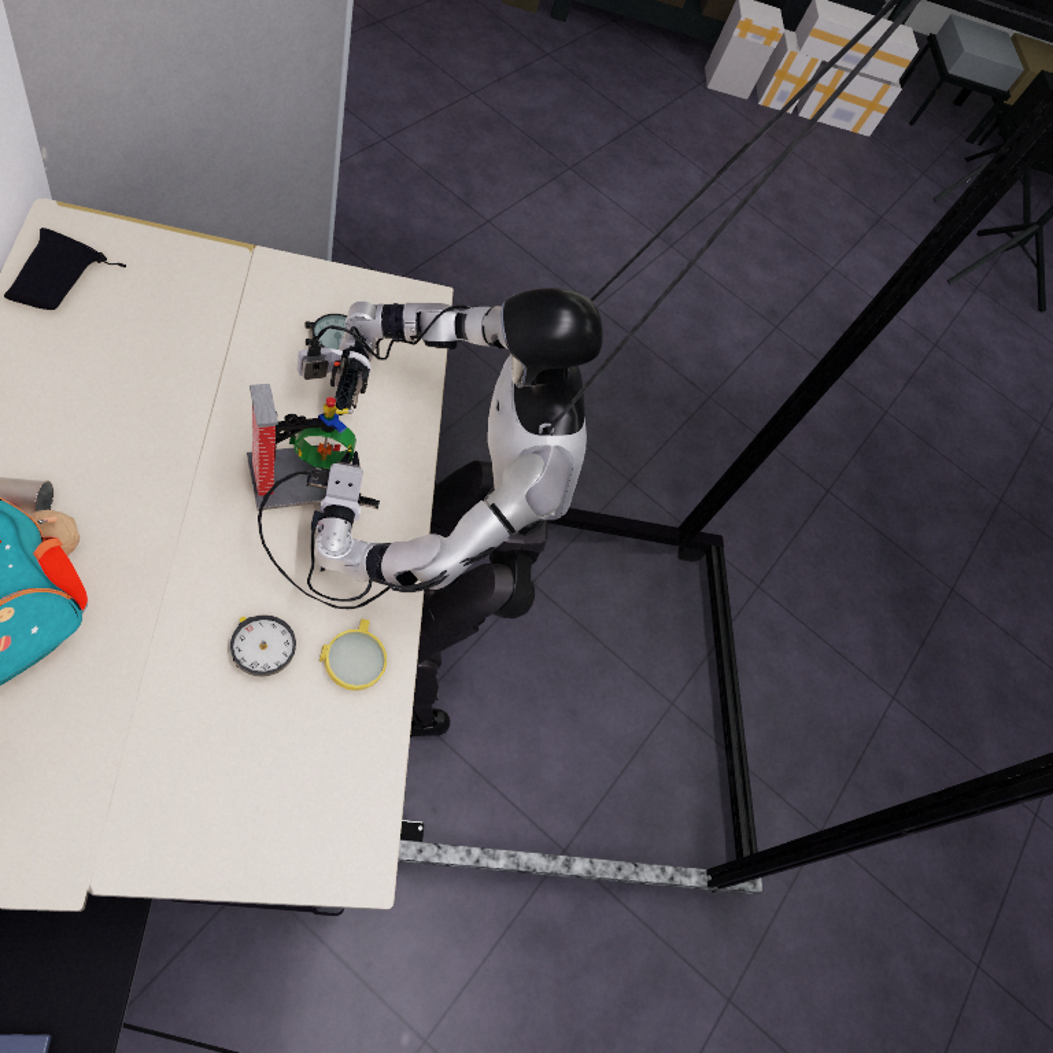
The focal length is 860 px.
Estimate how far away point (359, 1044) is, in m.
1.78
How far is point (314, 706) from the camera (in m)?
1.32
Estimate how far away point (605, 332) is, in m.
2.96
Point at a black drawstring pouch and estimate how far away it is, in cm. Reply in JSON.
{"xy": [67, 263], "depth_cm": 155.7}
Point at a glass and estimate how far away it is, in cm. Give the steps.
Position in the image: (362, 667)
Opposite edges: (329, 676), (382, 643)
Apparent size = √((382 − 329)² + (676 − 643)²) = 62 px
Real size ≈ 9.9 cm
Distance from the camera = focal length × real size ÷ apparent size = 860 × 9.9 ÷ 62 = 137.3 cm
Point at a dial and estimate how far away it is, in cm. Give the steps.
Position in the image: (269, 649)
Opposite edges: (230, 645), (295, 645)
Apparent size = 295 − 230 = 65 px
Real size ≈ 9.6 cm
Distance from the camera = focal length × real size ÷ apparent size = 860 × 9.6 ÷ 65 = 127.0 cm
